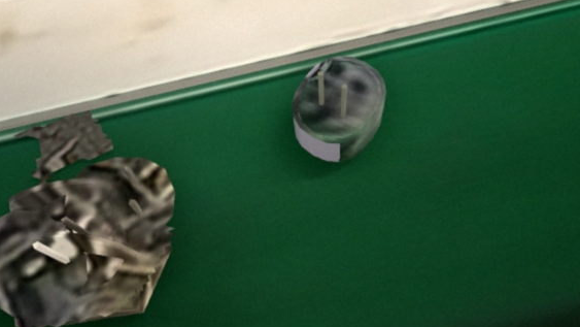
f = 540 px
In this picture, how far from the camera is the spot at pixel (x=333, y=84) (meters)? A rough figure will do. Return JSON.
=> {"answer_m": 0.15}
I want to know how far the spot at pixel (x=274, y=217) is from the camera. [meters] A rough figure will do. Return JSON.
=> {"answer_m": 0.15}
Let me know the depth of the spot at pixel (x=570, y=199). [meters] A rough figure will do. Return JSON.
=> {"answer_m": 0.15}
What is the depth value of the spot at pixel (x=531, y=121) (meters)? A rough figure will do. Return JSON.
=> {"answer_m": 0.15}
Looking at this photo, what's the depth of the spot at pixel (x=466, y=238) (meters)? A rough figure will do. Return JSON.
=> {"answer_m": 0.14}
